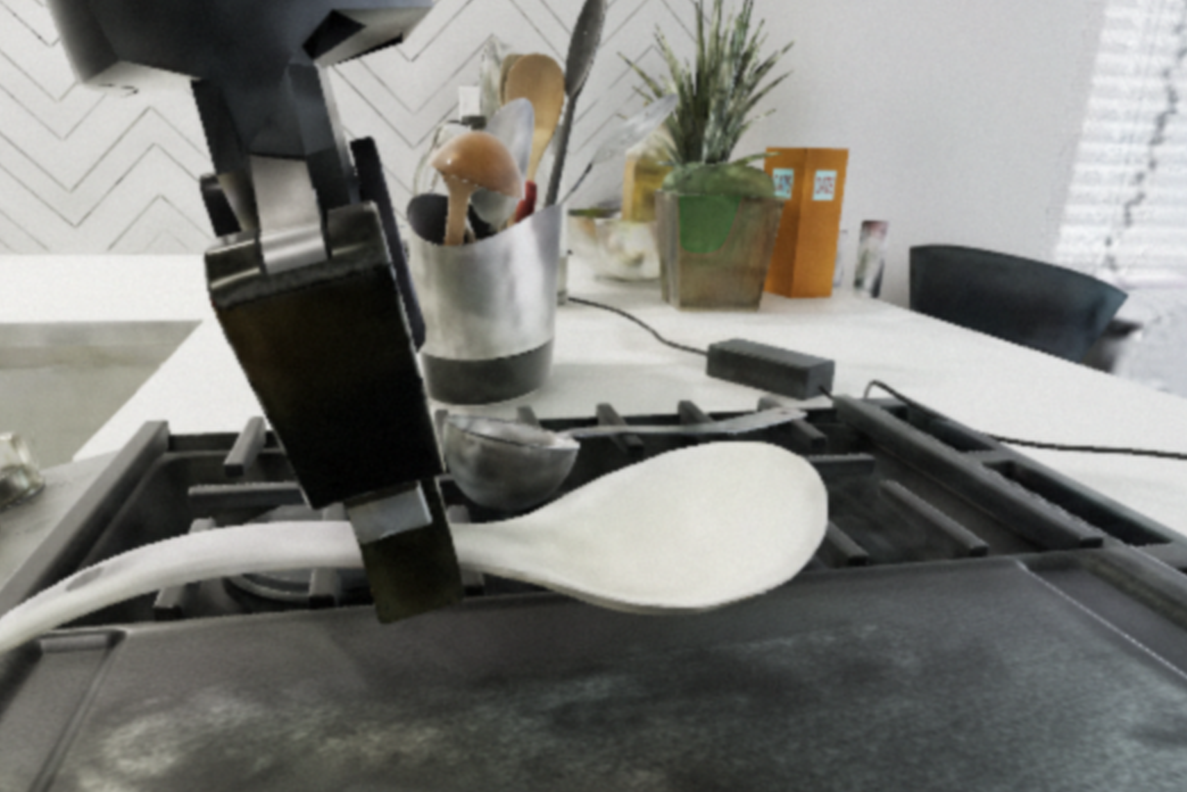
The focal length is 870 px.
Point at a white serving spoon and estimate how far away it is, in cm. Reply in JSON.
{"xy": [667, 513], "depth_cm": 25.6}
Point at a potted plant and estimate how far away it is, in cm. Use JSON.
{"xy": [708, 262], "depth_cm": 112.8}
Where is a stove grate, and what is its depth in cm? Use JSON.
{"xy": [48, 563], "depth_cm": 37.1}
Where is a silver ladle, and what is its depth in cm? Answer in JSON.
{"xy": [508, 449], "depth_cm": 40.3}
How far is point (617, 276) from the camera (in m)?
1.387
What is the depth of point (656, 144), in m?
1.280
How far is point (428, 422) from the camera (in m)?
0.158
